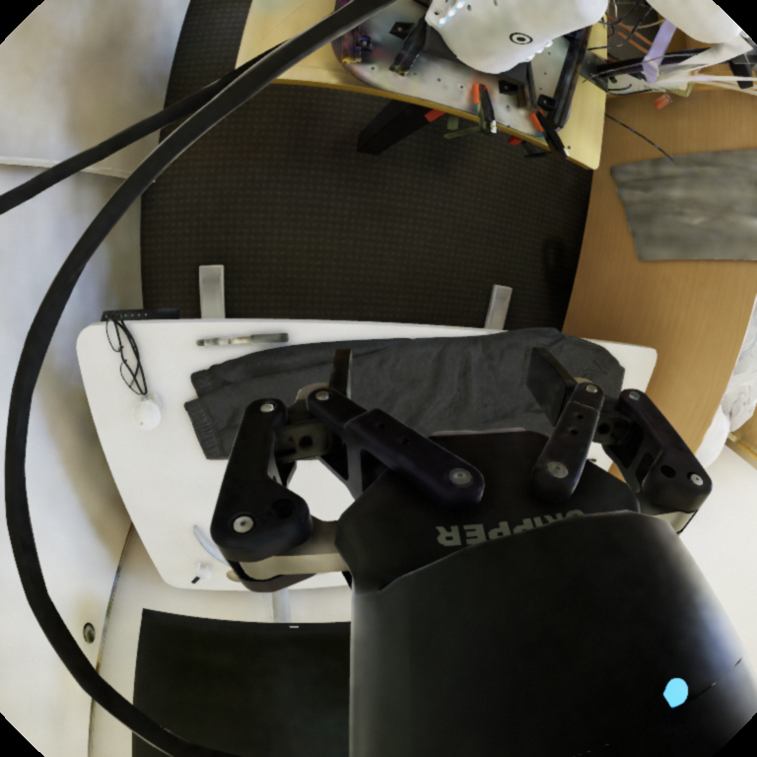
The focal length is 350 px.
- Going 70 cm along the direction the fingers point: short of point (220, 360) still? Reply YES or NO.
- NO
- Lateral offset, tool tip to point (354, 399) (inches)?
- 2.7 in left
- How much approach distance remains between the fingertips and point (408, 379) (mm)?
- 354 mm
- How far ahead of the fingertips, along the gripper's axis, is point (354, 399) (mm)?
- 330 mm
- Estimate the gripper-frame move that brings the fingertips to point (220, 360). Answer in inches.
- 10.8 in left; 5.8 in down; 11.6 in forward
